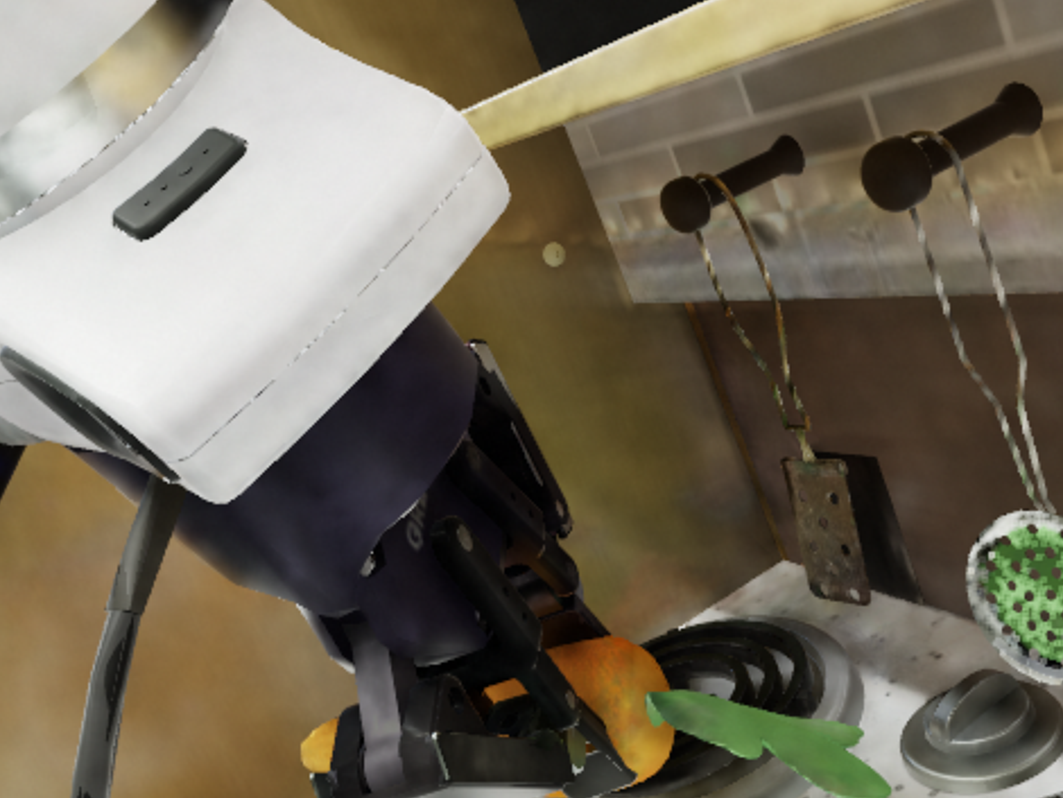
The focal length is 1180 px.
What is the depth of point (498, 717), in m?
0.290
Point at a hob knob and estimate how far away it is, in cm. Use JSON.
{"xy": [978, 724], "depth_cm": 37.4}
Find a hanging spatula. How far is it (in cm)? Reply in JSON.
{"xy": [840, 530], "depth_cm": 38.6}
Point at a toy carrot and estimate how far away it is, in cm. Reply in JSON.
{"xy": [643, 717], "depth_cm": 31.3}
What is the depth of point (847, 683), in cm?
42.6
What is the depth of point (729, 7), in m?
0.152
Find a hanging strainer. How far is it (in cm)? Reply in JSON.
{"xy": [978, 573], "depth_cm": 32.3}
